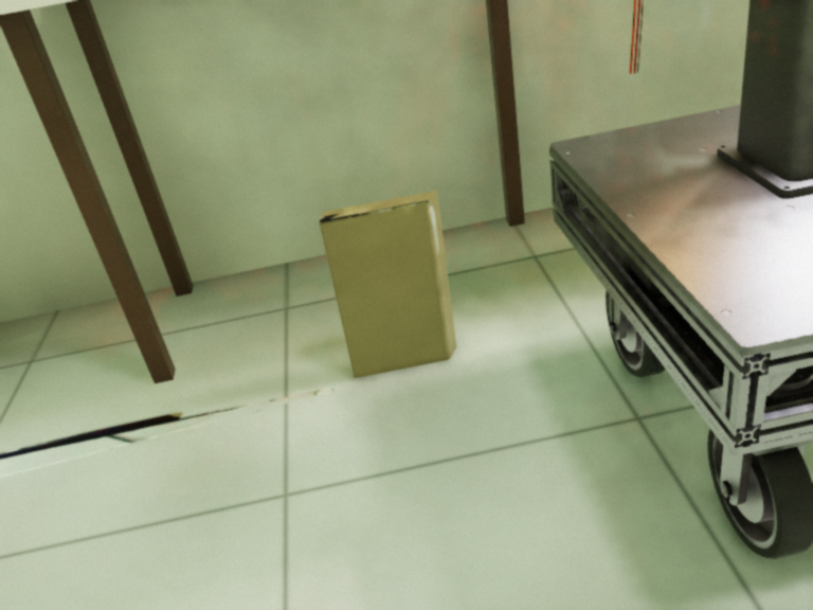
Q1. Would the box at x=378, y=306 go between two walls 0.4 meters apart?
A1. yep

Q2. Need depth of the box at x=378, y=306 from the camera.
A2. roughly 1.36 meters

